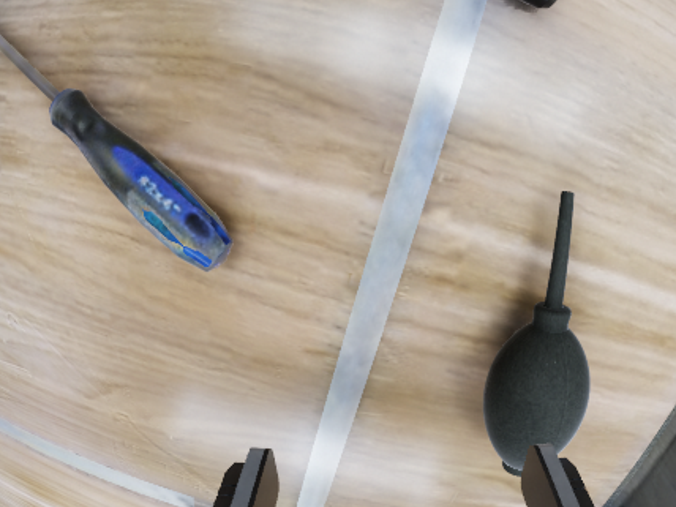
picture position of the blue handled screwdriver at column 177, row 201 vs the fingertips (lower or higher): higher
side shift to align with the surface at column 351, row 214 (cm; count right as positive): -2
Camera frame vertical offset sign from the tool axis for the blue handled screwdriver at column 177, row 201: up
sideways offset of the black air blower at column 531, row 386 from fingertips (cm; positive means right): 6
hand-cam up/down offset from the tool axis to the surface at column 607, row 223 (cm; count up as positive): 6
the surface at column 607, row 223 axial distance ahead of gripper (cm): 9
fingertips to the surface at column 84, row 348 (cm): 21
